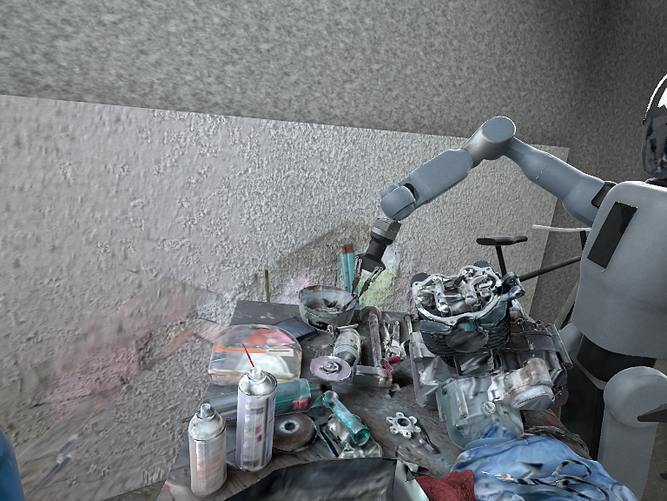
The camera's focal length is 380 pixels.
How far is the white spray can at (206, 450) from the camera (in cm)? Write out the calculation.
Real size ≈ 5.5 cm
Endpoints: (189, 450), (225, 450)
Apparent size = 225 - 189 = 36 px
Distance from the camera = focal length · real size / apparent size = 380 · 5.5 / 36 = 58.1 cm
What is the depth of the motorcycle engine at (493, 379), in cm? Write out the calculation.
Real size ≈ 32.4 cm
Endpoints: (470, 265), (506, 441)
Apparent size = √((506 - 470)² + (441 - 265)²) = 180 px
Distance from the camera = focal length · real size / apparent size = 380 · 32.4 / 180 = 68.4 cm
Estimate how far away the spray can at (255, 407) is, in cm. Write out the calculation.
Real size ≈ 6.2 cm
Endpoints: (237, 407), (274, 408)
Apparent size = √((274 - 237)² + (408 - 407)²) = 37 px
Distance from the camera = focal length · real size / apparent size = 380 · 6.2 / 37 = 63.7 cm
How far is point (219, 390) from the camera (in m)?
0.847
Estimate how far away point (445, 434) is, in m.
0.797
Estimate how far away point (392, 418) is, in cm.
81.7
